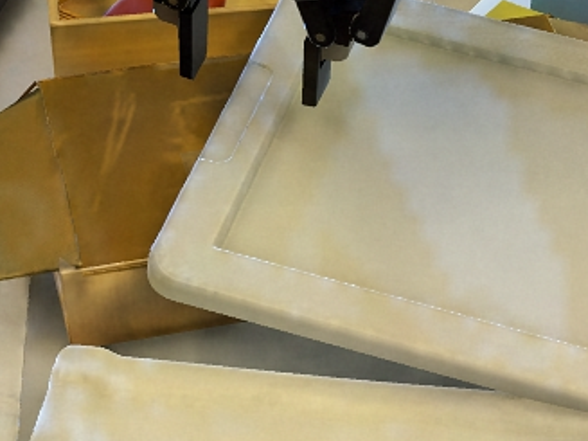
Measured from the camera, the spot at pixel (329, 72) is 0.854 m away.
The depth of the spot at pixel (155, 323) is 0.834 m.
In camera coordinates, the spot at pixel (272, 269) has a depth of 0.799 m.
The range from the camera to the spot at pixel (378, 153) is 0.854 m.
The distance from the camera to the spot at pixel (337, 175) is 0.844 m.
